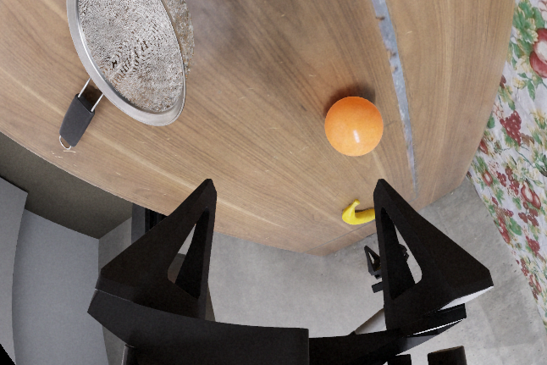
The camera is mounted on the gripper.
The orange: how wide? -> 72 millimetres.
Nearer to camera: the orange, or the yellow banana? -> The orange.
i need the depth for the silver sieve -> 182 millimetres.
